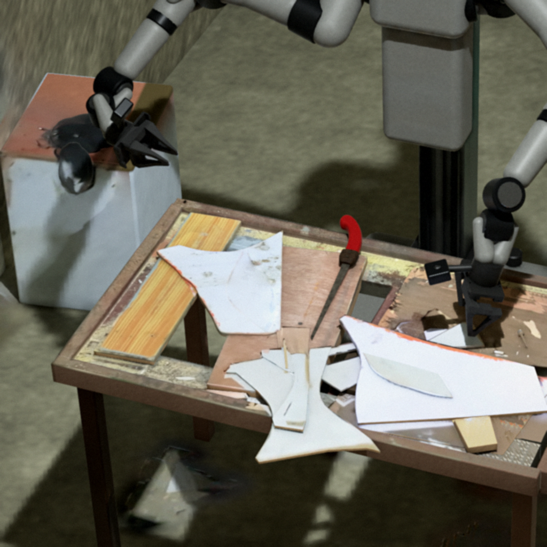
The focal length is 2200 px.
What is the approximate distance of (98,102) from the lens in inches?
169.79

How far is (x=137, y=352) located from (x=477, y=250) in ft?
2.148

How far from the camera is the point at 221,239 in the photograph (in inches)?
170.80

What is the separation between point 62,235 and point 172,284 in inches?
32.54

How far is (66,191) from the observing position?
4915 mm

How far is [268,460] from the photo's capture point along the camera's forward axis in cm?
380.4

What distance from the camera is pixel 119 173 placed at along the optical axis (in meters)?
4.848

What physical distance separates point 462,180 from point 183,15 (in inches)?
27.46

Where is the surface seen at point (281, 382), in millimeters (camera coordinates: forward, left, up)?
(3968, -15, -197)

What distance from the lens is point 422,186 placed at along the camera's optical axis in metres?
4.643

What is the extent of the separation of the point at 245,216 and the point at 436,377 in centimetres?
63.6

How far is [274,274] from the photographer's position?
4.231m

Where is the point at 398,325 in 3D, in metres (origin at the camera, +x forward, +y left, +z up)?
(4.117, -0.234, -0.096)

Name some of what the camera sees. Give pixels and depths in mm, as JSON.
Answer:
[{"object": "waisted white scrap", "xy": [285, 443], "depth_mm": 3837}, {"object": "pale yellow wood block", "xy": [474, 438], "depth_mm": 3832}, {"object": "tan-edged white scrap", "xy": [289, 418], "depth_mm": 3876}, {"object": "orange wood grain plank", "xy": [139, 342], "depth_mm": 4093}]

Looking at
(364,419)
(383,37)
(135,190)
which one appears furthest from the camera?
(135,190)

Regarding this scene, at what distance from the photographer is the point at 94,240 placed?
498.2 centimetres

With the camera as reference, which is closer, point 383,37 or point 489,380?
point 489,380
